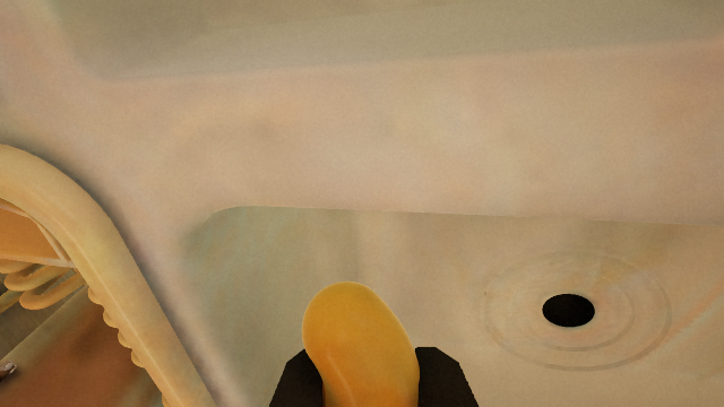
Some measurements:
Query: I'd like to know the distance between the yellow dish rack at <63, 210> and pixel <361, 217>. Give it in mm. Answer in JSON.
Result: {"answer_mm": 87}
Query: how far is pixel <74, 167> from the yellow banana at <385, 357> in real life
Give it in mm. Answer in JSON.
Result: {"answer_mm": 76}
Query: Give me the depth of the yellow banana at <385, 357>. Give it in mm. Answer in JSON.
Result: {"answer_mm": 88}
Query: So is pixel <76, 392> further from the camera than 280 mm, would you say? Answer in JSON.
Result: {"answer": false}
